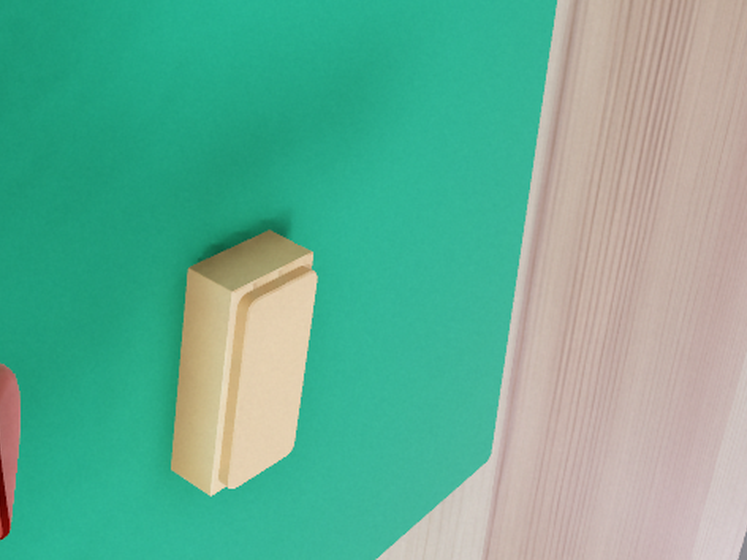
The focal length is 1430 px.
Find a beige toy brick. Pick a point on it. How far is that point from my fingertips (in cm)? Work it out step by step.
Where the fingertips would meet: pixel (233, 399), depth ≈ 10.7 cm
Beige toy brick: pixel (235, 344), depth ≈ 17.8 cm
Forward = object depth − fingertip depth = 17.8 − 10.7 = 7.1 cm
Right of the fingertips ≈ 0.2 cm
Down from the fingertips ≈ 0.2 cm
Straight-line distance = √(forward² + right² + down²) = √(7.1² + 0.2² + 0.2²) = 7.1 cm
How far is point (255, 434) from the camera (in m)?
0.188
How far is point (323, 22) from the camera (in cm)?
18.0
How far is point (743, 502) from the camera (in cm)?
48.7
